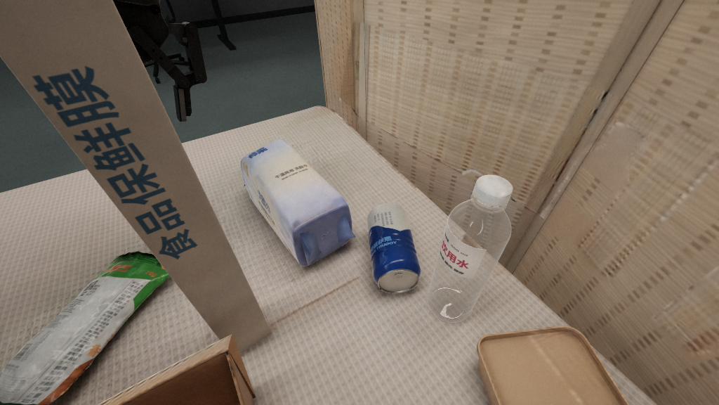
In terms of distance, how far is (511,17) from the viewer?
21.03 inches

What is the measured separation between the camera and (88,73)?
151 millimetres

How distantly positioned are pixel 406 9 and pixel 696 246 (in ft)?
2.062

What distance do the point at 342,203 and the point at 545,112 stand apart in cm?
46.4

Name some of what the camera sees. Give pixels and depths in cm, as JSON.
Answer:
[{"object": "clear water bottle", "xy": [486, 228], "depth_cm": 27.4}, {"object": "snack package", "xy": [78, 332], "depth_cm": 35.3}, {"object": "tall gray carton", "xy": [107, 85], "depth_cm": 15.7}, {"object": "tissue pack", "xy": [309, 226], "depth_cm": 39.1}]

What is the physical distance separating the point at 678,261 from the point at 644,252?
0.048 meters

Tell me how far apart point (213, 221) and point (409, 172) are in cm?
69.7

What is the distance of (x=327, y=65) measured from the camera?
44.76 inches

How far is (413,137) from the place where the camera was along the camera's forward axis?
2.629ft

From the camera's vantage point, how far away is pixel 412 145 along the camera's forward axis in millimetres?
819

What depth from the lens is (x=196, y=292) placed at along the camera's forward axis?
27.0 cm

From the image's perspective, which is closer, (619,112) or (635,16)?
(635,16)

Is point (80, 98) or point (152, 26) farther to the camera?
point (152, 26)

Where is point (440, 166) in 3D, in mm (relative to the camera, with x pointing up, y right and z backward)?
(94, 216, -806)

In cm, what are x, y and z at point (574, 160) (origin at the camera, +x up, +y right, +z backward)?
(8.3, 42.7, -60.3)

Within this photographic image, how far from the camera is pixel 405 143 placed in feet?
2.724

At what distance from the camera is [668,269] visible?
45.4 cm

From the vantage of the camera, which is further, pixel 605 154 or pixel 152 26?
pixel 605 154
